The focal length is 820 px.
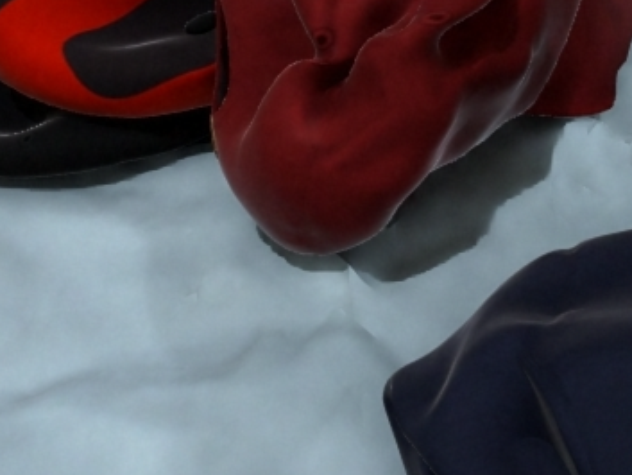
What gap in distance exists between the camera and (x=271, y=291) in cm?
29.9

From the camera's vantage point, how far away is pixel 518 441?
17.8 centimetres

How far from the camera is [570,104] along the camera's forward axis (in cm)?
30.0

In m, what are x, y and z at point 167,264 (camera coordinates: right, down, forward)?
(-0.056, 0.010, 0.323)

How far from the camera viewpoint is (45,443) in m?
0.27

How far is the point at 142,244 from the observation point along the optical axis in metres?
0.34

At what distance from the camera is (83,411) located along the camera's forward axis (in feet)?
0.90

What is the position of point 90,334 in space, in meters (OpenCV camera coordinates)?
(-0.081, 0.035, 0.312)

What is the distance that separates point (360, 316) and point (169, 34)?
152 mm

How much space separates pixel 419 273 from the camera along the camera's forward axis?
11.14 inches

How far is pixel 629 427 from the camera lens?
0.500 ft

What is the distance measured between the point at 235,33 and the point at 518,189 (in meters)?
0.12

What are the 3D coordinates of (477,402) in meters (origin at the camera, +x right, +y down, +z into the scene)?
(0.035, 0.036, 0.178)

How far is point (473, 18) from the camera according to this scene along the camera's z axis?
9.71 inches
